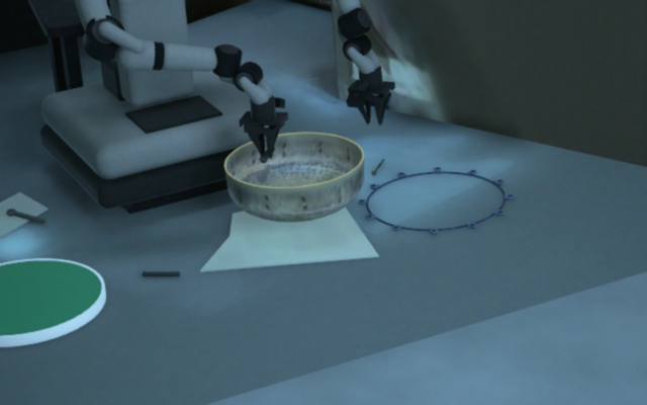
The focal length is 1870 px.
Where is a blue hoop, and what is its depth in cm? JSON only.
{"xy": [370, 217], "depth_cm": 438.5}
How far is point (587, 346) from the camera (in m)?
3.770
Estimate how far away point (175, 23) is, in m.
4.504
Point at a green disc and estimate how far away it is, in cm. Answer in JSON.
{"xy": [24, 303], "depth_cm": 407.8}
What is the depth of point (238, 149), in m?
4.451
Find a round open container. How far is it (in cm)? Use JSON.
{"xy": [325, 175], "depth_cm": 451.1}
